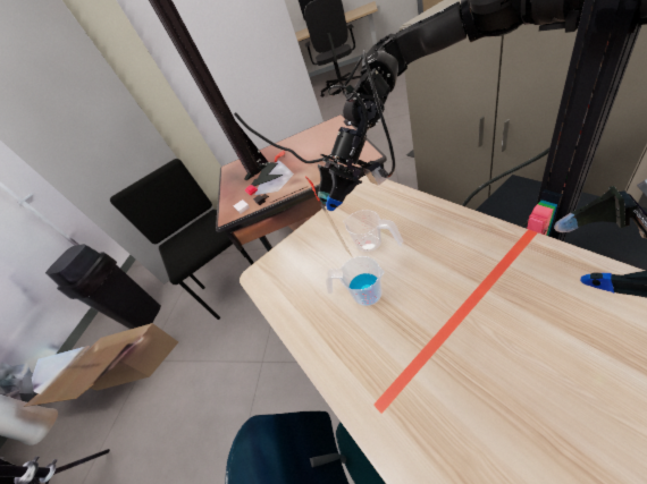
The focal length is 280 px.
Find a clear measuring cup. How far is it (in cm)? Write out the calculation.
Pixel: (369, 271)
Endpoints: (331, 268), (381, 287)
Size in the image = √((381 - 331)² + (287 - 268)²) = 53 px
Real size ≈ 12.1 cm
Depth = focal length · real size / size in the image = 280 · 12.1 / 53 = 63.9 cm
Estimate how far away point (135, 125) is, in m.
1.70
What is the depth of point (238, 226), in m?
1.12
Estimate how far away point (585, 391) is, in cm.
44.2
